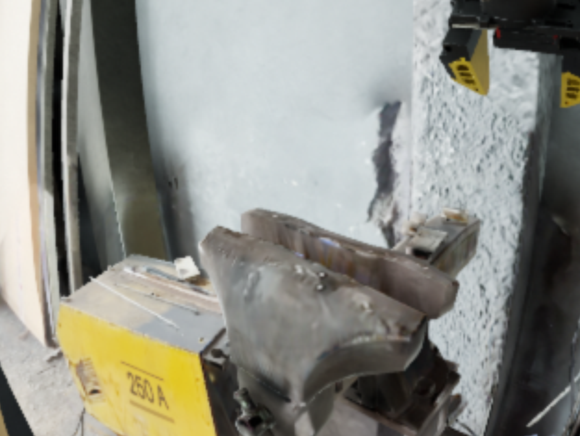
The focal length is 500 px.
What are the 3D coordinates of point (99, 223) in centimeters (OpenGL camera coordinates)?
(-64.0, -2.3, -158.5)

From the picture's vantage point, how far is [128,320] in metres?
0.99

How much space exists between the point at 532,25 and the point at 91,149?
139.6 cm

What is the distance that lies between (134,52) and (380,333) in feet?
4.25

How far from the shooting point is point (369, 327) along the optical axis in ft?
0.96

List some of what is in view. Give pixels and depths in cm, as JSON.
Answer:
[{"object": "yellow welding machine", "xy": [125, 373], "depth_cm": 104.5}]

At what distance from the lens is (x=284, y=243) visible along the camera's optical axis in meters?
0.40

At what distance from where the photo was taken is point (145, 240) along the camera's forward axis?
1556 mm

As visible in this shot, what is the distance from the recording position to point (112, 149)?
1.39 metres

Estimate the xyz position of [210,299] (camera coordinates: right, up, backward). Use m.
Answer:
(-0.170, -0.174, -1.042)

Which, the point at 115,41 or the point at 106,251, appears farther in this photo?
the point at 106,251

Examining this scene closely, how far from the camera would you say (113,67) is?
131.4cm

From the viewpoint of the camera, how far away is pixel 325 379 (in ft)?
1.03

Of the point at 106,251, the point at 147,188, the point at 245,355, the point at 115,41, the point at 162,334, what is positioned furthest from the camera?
the point at 106,251

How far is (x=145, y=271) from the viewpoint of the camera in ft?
3.72

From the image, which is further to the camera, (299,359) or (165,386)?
(165,386)

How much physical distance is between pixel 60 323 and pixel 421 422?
3.180 feet

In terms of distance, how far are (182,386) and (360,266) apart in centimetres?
73.6
